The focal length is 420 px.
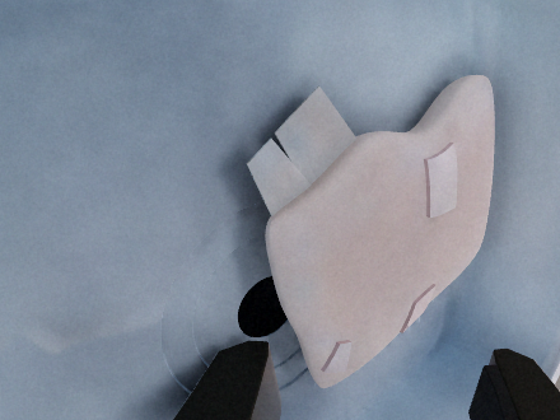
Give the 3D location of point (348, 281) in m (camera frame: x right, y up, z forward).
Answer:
(0.015, -0.016, 0.093)

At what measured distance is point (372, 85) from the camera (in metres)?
0.098

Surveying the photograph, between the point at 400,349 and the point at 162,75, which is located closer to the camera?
the point at 162,75

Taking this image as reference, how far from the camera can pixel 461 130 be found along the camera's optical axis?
0.341ft

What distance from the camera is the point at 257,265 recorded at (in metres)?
0.099

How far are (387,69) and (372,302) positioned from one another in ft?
0.194

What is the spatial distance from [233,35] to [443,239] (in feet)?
0.266

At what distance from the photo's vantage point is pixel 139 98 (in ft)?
0.220

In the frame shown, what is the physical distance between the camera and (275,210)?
0.084m

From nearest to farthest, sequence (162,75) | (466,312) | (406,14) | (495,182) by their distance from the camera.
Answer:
(162,75) → (406,14) → (495,182) → (466,312)

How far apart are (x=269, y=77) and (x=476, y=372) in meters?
0.154

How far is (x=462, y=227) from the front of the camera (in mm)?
118

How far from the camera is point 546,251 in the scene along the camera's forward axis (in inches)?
5.15

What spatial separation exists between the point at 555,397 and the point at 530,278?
0.083 metres

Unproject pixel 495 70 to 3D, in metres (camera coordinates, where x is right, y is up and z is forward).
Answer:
(0.072, 0.047, 0.121)

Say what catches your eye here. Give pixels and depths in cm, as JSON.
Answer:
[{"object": "pale slab", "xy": [355, 253], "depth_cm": 9.1}]

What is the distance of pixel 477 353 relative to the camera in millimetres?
165

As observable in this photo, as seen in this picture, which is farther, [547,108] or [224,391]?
[547,108]
